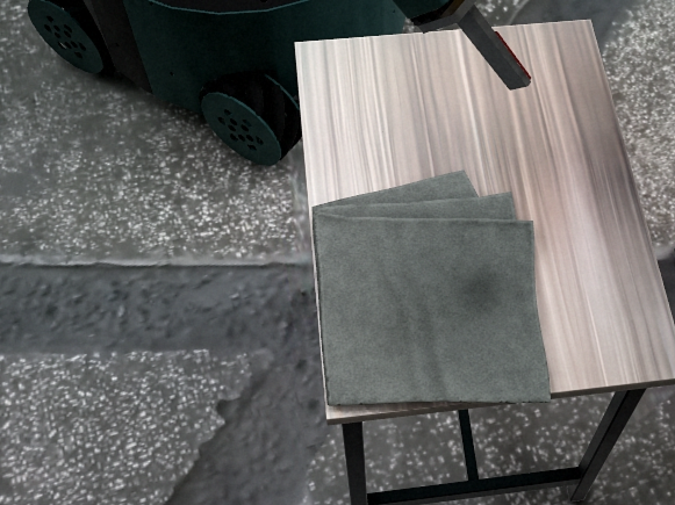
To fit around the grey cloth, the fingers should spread 7.5 inches.
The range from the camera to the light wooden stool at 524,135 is 38.3 inches.
